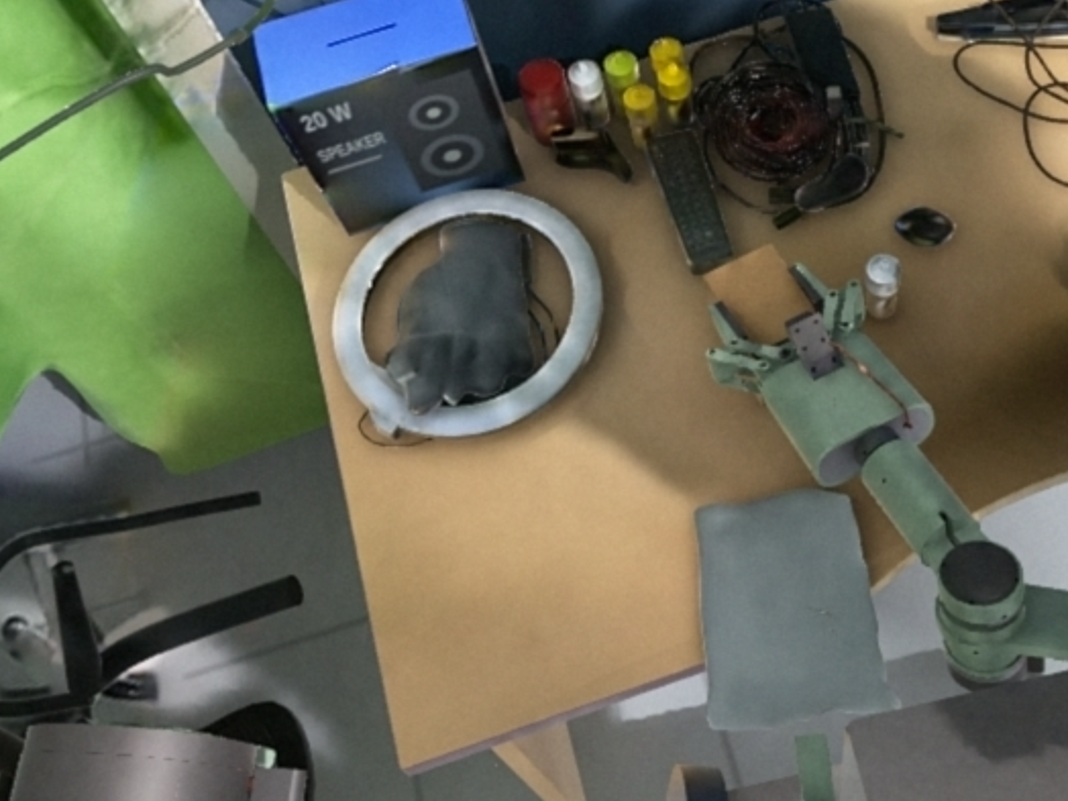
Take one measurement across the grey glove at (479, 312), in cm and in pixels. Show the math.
Physical size ≈ 12.1 cm
Endpoints: (397, 323), (527, 306)
Size in pixels = sqrt((527 - 397)^2 + (323 - 306)^2) = 131 px
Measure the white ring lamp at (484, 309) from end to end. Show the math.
Physical size ≈ 24.8 cm
Endpoints: (336, 355), (598, 275)
Size in pixels = sqrt((598 - 336)^2 + (355 - 275)^2) = 274 px
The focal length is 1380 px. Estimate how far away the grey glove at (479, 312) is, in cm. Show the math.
Distance from the camera = focal length * physical size / size in pixels = 1380 * 12.1 / 131 = 127.5 cm
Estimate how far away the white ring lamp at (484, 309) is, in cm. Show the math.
Distance from the camera = focal length * physical size / size in pixels = 1380 * 24.8 / 274 = 124.9 cm
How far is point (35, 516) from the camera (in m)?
2.064
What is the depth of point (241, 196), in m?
1.531
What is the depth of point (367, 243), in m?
1.315
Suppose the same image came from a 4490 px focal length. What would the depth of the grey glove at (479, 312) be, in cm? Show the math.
Distance from the camera = focal length * physical size / size in pixels = 4490 * 12.1 / 131 = 414.7 cm
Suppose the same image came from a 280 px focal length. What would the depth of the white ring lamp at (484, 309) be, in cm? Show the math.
Distance from the camera = focal length * physical size / size in pixels = 280 * 24.8 / 274 = 25.3 cm
